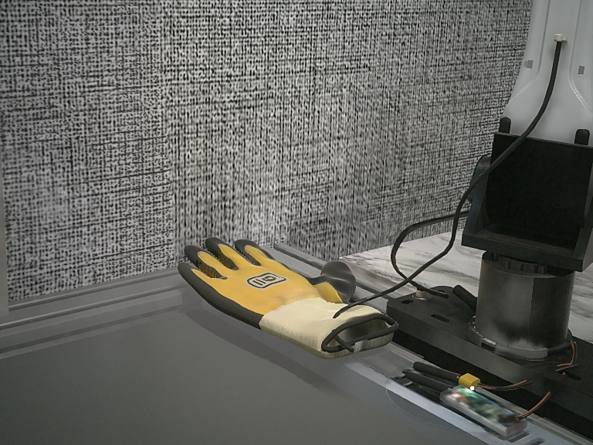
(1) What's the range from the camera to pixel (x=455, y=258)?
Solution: About 88.0 cm.
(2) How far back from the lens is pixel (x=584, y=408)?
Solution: About 55.8 cm.
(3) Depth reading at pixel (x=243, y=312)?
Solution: About 69.0 cm.
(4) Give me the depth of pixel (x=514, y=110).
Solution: About 59.7 cm.
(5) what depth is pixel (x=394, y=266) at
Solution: About 70.0 cm.
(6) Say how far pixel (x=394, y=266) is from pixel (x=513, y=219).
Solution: About 11.9 cm.
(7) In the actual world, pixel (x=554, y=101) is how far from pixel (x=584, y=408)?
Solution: About 19.2 cm.
